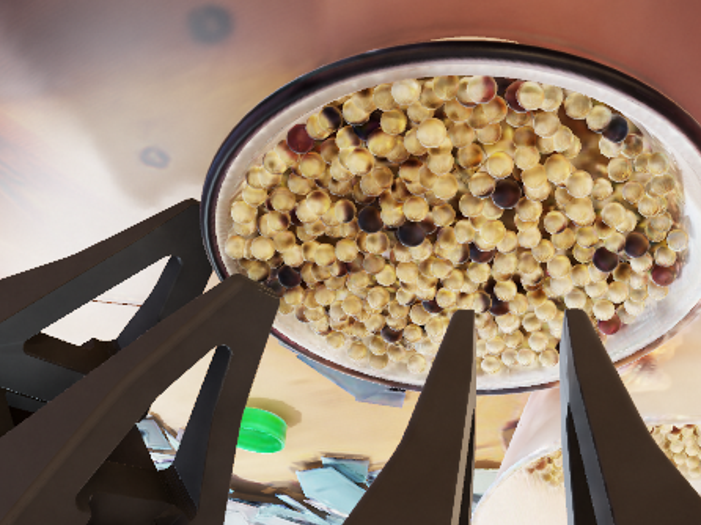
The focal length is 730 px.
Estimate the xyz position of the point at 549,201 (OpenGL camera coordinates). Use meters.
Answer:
(0.043, 0.013, -0.151)

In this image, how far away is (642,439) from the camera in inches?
3.31

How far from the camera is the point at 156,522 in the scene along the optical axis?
17.1 centimetres

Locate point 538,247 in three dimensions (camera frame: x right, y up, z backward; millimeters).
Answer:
(40, 3, -153)

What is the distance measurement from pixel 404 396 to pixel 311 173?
0.544 ft

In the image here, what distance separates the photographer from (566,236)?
15.2 centimetres

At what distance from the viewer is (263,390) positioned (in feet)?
1.023

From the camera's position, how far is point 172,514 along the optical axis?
0.561ft

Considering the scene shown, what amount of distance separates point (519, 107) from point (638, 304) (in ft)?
0.223

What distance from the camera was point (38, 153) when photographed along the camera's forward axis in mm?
211

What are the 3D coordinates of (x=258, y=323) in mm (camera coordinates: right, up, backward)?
(-20, -13, -160)

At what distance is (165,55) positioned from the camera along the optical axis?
6.86 inches

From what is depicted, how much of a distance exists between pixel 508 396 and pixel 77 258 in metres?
0.187

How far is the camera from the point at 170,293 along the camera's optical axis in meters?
0.183

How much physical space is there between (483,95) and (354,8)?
0.051 meters

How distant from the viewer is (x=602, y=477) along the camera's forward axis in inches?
3.15

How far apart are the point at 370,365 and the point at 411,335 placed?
0.065 ft
